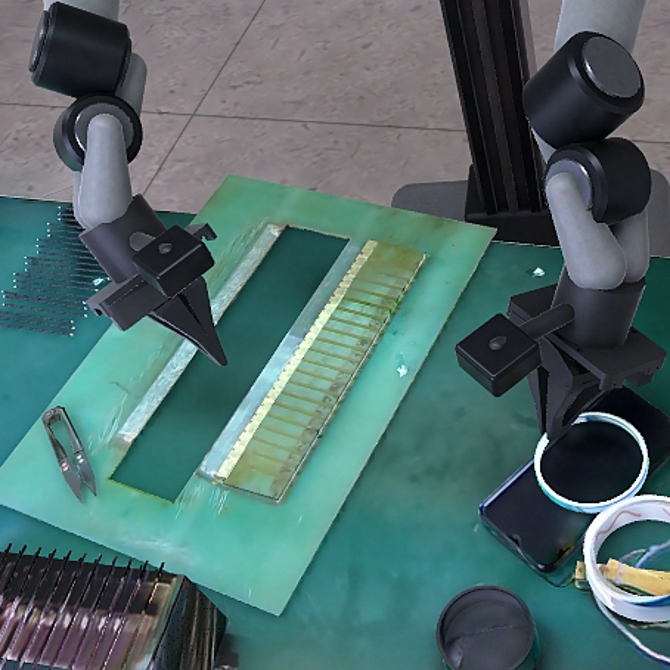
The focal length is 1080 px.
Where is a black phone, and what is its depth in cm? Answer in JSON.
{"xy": [565, 532], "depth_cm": 76.9}
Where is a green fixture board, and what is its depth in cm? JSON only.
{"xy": [418, 260], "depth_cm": 97.1}
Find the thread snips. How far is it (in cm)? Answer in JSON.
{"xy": [62, 455], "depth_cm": 89.6}
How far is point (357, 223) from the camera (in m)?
1.022
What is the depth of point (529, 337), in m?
0.701
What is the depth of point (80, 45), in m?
0.777
